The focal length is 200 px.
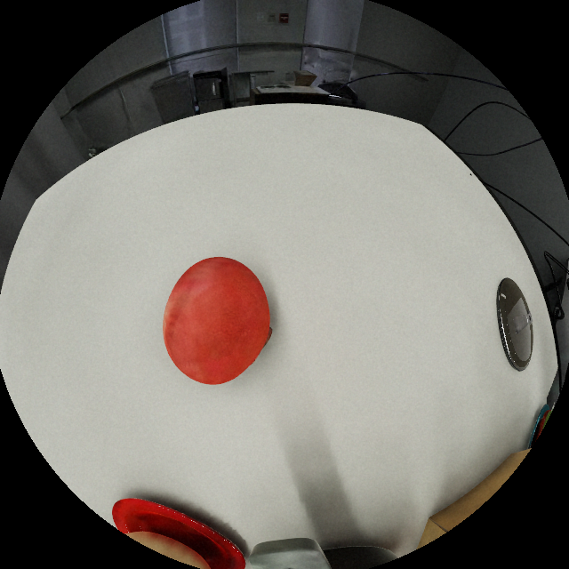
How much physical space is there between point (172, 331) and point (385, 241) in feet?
0.49

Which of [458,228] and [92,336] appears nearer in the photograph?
[92,336]

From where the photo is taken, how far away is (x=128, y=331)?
0.10 m

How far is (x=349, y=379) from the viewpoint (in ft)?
0.34

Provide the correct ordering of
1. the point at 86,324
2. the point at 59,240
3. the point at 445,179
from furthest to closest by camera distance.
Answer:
the point at 445,179 > the point at 59,240 > the point at 86,324

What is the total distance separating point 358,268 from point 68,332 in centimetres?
23.7

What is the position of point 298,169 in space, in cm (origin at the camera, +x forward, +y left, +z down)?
(17.1, -1.3, -10.8)

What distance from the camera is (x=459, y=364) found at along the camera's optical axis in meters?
0.11

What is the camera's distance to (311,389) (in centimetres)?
10.1

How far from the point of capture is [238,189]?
155mm

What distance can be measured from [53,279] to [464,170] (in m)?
0.63

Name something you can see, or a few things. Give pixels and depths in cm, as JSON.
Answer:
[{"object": "round lid", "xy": [510, 316], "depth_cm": 11.3}, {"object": "red toy fruit", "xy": [197, 328], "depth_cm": 6.1}]

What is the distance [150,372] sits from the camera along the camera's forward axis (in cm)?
9.7

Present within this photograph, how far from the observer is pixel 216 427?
89 mm

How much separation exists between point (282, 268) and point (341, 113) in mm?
325

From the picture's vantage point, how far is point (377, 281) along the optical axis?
129mm

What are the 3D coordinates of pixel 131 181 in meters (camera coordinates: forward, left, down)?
(0.162, 0.171, -0.114)

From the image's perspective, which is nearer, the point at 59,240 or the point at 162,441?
the point at 162,441
